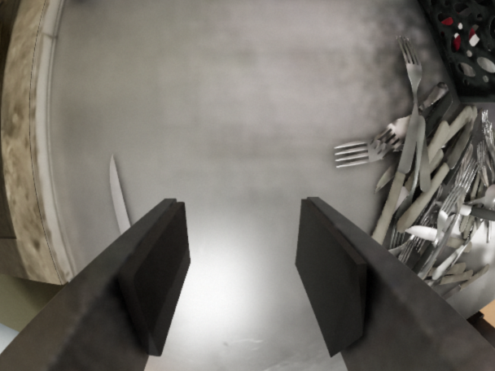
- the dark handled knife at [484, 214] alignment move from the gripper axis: Right by 359 mm, down by 46 mm
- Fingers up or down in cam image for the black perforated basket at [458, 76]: Up
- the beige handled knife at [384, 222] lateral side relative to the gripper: Right
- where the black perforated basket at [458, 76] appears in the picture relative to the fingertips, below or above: Above
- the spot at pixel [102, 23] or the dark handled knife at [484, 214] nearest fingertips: The spot at pixel [102, 23]
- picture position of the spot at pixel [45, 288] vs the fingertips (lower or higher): Lower
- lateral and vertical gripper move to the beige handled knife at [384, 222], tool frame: Right by 155 mm, down by 52 mm
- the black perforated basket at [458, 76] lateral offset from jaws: Right by 287 mm
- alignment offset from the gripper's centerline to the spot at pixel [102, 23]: Left by 159 mm, up by 177 mm
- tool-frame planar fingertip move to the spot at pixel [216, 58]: Left by 22 mm, up by 107 mm
